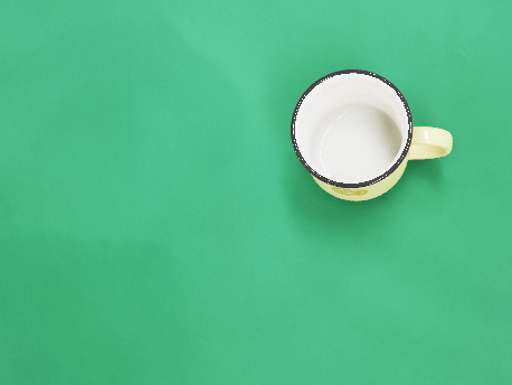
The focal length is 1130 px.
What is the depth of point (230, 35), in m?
0.994
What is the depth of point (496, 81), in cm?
97.5
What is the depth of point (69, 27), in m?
1.004
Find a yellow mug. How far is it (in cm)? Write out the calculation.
Pixel: (334, 131)
Edges: (305, 90), (401, 174)
Apparent size = √((401 - 305)² + (174 - 90)²) = 128 px
True size ≈ 10.5 cm
Distance from the camera = focal length × true size / apparent size = 1130 × 10.5 / 128 = 92.7 cm
